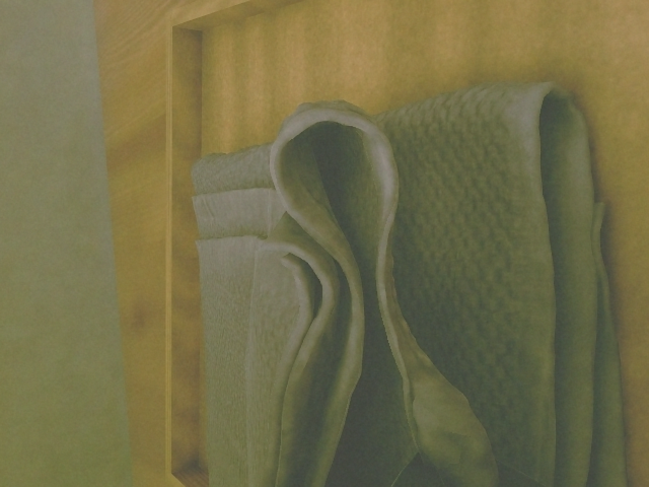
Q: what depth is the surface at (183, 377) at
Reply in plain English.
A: 36.7 centimetres or so.
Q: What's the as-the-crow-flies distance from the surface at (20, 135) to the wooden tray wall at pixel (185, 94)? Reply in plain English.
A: It comes to 22.9 centimetres.
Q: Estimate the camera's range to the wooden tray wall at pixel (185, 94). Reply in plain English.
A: Approximately 34.7 centimetres.
